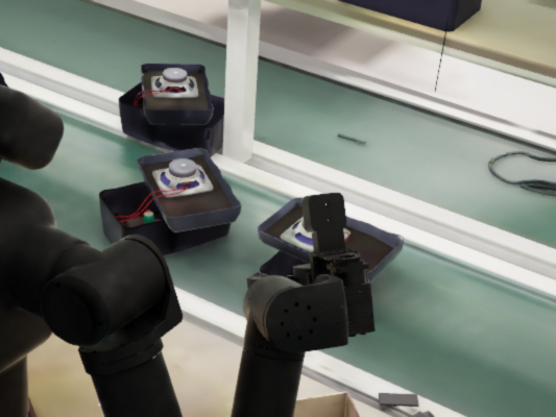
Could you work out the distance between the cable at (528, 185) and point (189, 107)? 75 cm
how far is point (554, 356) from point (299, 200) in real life 54 cm
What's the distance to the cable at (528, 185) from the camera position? 232 cm
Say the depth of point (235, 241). 209 cm
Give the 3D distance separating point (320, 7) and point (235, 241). 48 cm
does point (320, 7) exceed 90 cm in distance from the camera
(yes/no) yes
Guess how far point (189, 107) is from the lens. 230 cm
